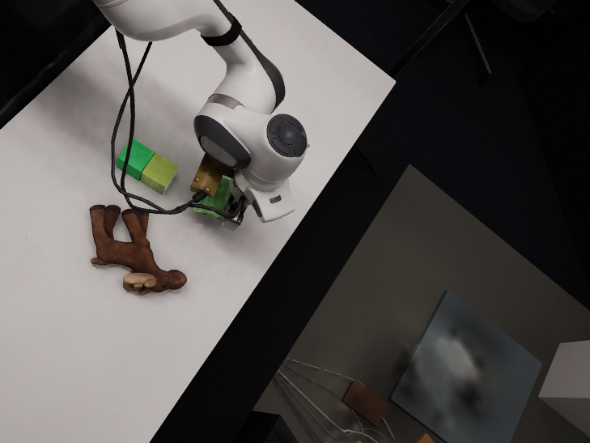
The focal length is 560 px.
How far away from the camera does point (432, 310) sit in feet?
7.16

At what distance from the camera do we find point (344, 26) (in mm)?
2421

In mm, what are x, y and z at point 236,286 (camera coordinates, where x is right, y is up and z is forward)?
(-124, -137, 1189)

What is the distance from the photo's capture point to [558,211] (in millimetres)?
2534

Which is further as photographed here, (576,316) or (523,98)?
(523,98)

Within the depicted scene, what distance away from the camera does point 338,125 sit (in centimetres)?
138.2

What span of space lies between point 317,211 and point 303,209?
33.39 inches

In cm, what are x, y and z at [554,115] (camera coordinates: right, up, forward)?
(116.0, 47.4, 250.6)

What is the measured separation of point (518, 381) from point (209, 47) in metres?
1.73

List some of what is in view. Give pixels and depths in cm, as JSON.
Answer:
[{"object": "brown toy", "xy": [142, 255], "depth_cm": 108.8}, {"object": "yellow green cube", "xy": [157, 167], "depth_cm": 114.6}]

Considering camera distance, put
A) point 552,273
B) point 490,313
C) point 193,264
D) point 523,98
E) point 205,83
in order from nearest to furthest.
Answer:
point 193,264, point 205,83, point 490,313, point 552,273, point 523,98

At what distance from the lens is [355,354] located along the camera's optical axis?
2.03 meters

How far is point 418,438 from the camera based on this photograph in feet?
6.58

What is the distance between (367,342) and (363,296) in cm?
17.0

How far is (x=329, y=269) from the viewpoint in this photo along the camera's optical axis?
2.09 meters

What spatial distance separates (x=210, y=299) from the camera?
116.3cm

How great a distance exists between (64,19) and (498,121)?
197.7 centimetres

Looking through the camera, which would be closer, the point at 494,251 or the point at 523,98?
the point at 494,251
